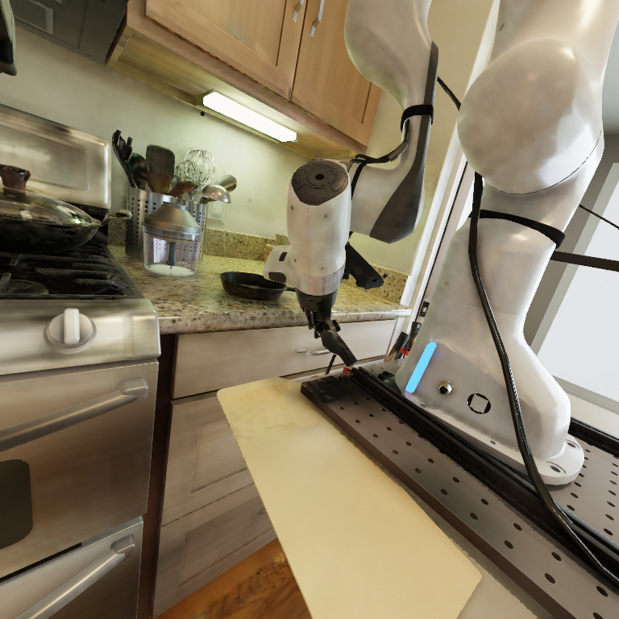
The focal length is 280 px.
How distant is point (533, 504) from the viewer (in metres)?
0.239

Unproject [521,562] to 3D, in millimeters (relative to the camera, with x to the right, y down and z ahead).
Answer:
(151, 180, 203)

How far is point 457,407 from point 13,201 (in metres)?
0.752

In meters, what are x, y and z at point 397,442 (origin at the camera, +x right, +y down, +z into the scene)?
(0.093, 0.141, 0.300)

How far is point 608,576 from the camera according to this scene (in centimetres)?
19.9

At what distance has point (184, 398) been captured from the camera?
55.3 centimetres

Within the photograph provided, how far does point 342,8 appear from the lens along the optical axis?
81.4 cm

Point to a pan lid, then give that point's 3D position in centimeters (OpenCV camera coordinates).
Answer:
(51, 213), at (-46.3, -17.3, 51.1)

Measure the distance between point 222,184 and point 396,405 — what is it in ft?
2.886

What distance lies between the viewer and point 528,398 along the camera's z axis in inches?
11.69

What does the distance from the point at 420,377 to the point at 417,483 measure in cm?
14.1

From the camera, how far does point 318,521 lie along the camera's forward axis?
8.52 inches

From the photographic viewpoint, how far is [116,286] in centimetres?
47.5

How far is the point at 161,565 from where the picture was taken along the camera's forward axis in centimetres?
64.0

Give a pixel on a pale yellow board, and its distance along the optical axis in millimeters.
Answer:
(351, 557), 196 millimeters

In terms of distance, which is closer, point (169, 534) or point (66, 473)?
point (66, 473)

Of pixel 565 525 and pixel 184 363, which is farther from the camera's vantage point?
pixel 184 363

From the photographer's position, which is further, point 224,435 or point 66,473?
point 224,435

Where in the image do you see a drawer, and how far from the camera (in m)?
[203, 554], 0.731 m

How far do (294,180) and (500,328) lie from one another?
0.298 meters

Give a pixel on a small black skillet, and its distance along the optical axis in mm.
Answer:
(242, 288), 610 mm
